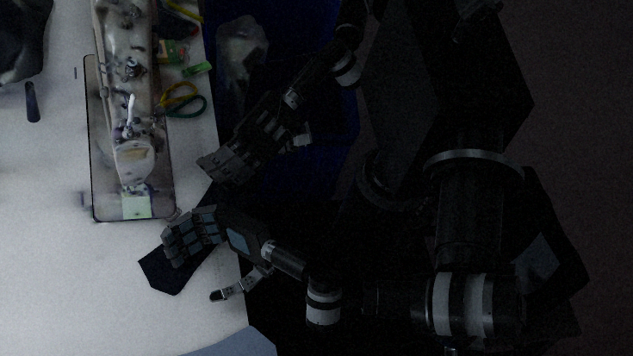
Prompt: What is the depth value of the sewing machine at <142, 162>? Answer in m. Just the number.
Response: 1.72

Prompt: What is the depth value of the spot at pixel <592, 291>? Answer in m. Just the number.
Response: 2.87

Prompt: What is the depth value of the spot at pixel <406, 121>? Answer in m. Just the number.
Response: 1.46

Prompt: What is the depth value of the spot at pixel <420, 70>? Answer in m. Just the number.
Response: 1.39

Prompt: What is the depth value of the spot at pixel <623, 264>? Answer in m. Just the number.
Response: 2.96

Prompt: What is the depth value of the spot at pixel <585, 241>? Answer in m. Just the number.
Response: 2.98

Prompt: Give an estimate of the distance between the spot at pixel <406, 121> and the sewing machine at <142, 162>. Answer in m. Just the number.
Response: 0.59

